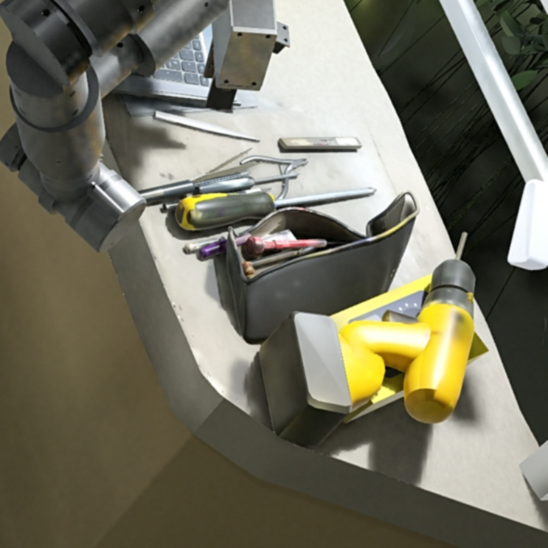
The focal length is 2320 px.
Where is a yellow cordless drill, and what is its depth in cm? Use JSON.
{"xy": [299, 360], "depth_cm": 215.9}
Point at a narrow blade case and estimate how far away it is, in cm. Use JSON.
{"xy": [348, 142], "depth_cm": 244.4}
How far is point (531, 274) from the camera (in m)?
3.35
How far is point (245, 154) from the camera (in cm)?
238.8
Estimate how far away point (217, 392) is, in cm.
219.2
